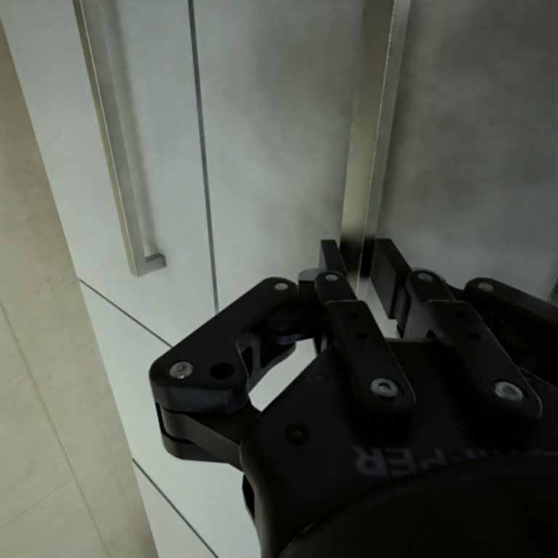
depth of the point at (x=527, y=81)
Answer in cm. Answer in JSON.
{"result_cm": 12.3}
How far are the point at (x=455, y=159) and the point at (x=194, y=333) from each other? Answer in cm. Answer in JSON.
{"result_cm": 12.8}
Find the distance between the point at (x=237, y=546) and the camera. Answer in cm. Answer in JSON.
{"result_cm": 51.5}
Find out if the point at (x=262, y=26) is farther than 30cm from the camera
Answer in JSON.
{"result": false}
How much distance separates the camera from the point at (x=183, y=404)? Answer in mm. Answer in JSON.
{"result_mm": 80}
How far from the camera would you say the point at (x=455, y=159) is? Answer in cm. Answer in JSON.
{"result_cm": 14.6}
